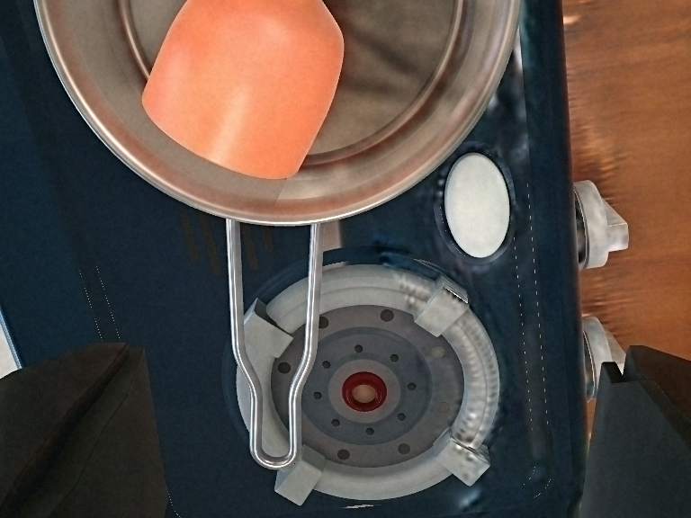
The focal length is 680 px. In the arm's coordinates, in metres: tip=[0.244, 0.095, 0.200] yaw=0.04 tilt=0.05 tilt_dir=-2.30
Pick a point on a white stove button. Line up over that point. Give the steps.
White stove button: pixel (480, 211)
Going straight down, the gripper lands at: (373, 192)
Gap right in the picture ~ 0.029 m
Gap up in the picture ~ -0.004 m
Picture right, in the arm's axes = (cos(yaw), sin(yaw)) = (cos(0.04), sin(0.04)) = (0.999, 0.040)
Picture up, in the arm's axes = (-sin(yaw), cos(yaw)) = (-0.040, 0.999)
Move = gap right * picture right + gap up * picture up = 0.029 * (0.999, 0.040) + (-0.004) * (-0.040, 0.999) = (0.029, -0.003) m
Target = tip + move = (0.244, 0.095) + (0.029, -0.003) = (0.273, 0.092) m
Distance to move = sqrt(0.029**2 + (-0.003)**2) = 0.029 m
Lined up before moving (within 0.02 m)? 0.029 >= 0.02, so no
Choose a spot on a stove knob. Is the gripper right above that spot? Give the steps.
Stove knob: pixel (602, 227)
Going straight down, the gripper lands at: (373, 192)
Gap right in the picture ~ 0.068 m
Gap up in the picture ~ -0.013 m
Picture right, in the arm's axes = (cos(yaw), sin(yaw)) = (cos(0.04), sin(0.04)) = (0.999, 0.040)
Picture up, in the arm's axes = (-sin(yaw), cos(yaw)) = (-0.040, 0.999)
Move = gap right * picture right + gap up * picture up = 0.068 * (0.999, 0.040) + (-0.013) * (-0.040, 0.999) = (0.068, -0.010) m
Target = tip + move = (0.244, 0.095) + (0.068, -0.010) = (0.312, 0.085) m
Distance to move = sqrt(0.068**2 + (-0.010)**2) = 0.069 m
Lined up (within 0.02 m)? 0.069 >= 0.02, so no
